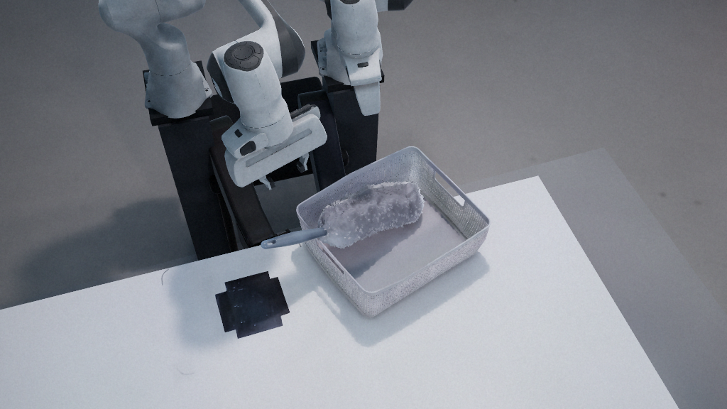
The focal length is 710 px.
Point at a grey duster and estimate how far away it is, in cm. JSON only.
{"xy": [346, 214], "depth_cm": 150.3}
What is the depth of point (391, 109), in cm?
298.6
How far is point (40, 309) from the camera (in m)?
1.531
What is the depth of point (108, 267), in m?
2.486
